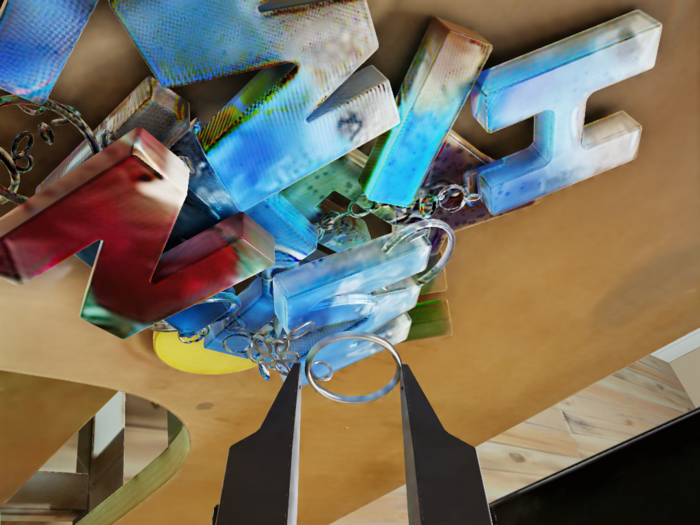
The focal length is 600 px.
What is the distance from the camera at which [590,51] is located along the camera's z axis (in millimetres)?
128

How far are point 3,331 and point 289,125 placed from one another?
12.0 centimetres

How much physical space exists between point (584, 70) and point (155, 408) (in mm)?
686

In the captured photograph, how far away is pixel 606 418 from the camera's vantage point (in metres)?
1.668

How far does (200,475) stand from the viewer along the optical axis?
304mm

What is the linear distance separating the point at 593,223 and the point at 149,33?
154 millimetres

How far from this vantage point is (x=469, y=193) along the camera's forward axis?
161 mm

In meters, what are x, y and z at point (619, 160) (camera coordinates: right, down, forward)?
(0.070, -0.026, 0.155)

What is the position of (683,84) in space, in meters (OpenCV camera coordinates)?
(0.087, -0.047, 0.157)

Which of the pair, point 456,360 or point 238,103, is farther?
point 456,360

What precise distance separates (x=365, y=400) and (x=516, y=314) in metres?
0.103

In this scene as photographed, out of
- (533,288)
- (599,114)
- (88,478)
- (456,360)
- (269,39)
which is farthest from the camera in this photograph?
(88,478)

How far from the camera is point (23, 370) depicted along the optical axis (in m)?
0.198

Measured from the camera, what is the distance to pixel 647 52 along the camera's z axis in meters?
0.133

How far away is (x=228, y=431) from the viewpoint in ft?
0.883

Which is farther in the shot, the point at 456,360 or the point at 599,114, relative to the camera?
the point at 456,360

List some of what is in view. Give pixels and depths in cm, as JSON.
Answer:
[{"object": "silver metal ring", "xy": [378, 340], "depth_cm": 14.5}, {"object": "red letter pendant", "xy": [119, 289], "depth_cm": 13.5}]

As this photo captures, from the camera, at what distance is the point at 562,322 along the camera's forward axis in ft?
0.826
